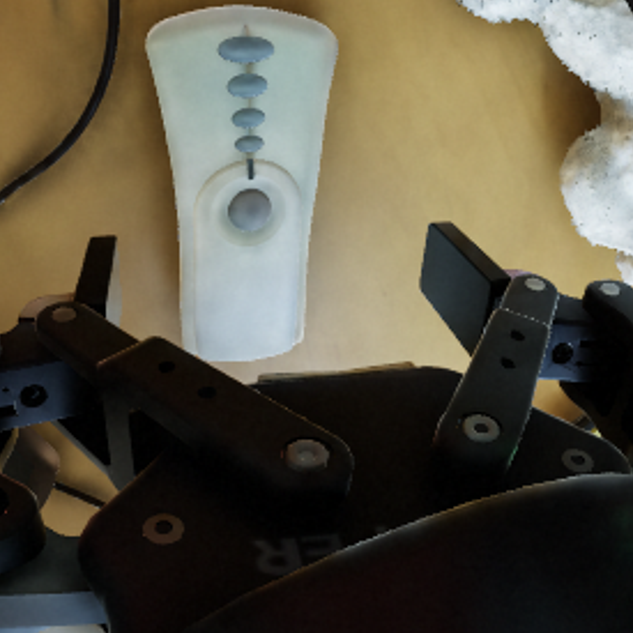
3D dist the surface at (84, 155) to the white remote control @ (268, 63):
0.078 m
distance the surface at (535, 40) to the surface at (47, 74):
0.196 m
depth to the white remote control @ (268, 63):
0.173 m
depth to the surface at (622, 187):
0.223 m
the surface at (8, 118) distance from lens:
0.185 m
